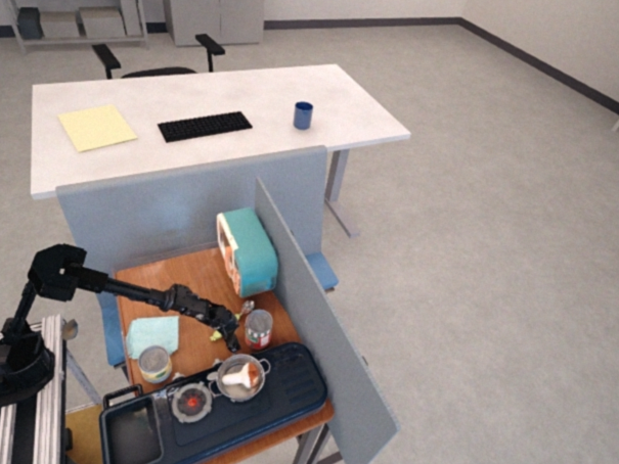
Next: point (76, 410) or point (261, 91), which is closer to the camera?
Point (76, 410)

Need depth of point (137, 329) from the camera. [centimetres]
96.2 cm

Compare point (285, 321) with the keyboard seen at (223, 120): which one is closer to the camera?
Point (285, 321)

Say the depth of point (160, 277). [centimetres]
108.8 cm

Compute the depth of the silver metal pot seen at (234, 393) in camera coordinates. [centimetres]
83.3 cm

Can you tell if point (255, 157) is more than 290 cm away from the camera?
No

